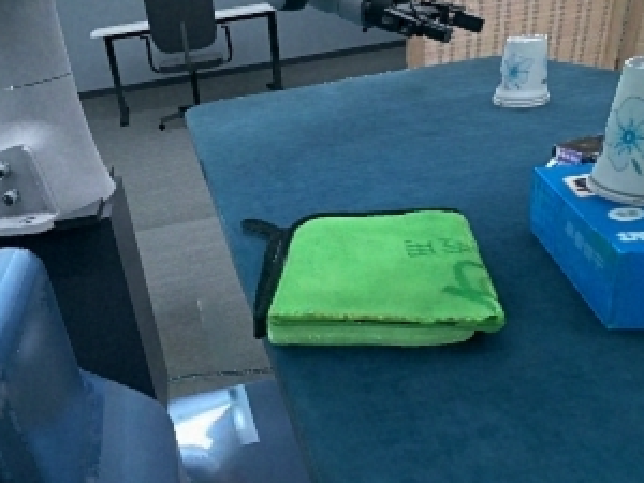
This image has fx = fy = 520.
<question>What's the z-distance of pixel (329, 282) from the camera, in m?</question>
<answer>0.341</answer>
<question>Which is at a greater distance from the camera, pixel (35, 344) or pixel (359, 93)?</question>
<answer>pixel (359, 93)</answer>
<question>How far into the scene is the green cloth near (417, 301), counting from the camera, in m?</question>
<answer>0.320</answer>
<question>Could you estimate how far pixel (602, 301) is from the camera, in m?</question>
<answer>0.336</answer>
<question>What is the depth value of pixel (542, 430), in m?</question>
<answer>0.268</answer>
<question>Tell me which of pixel (76, 436) and pixel (625, 316) is more distant from the lens.</question>
<answer>pixel (76, 436)</answer>
<question>how far pixel (542, 430) from the green cloth near (417, 301)
(in m)</question>
<answer>0.088</answer>
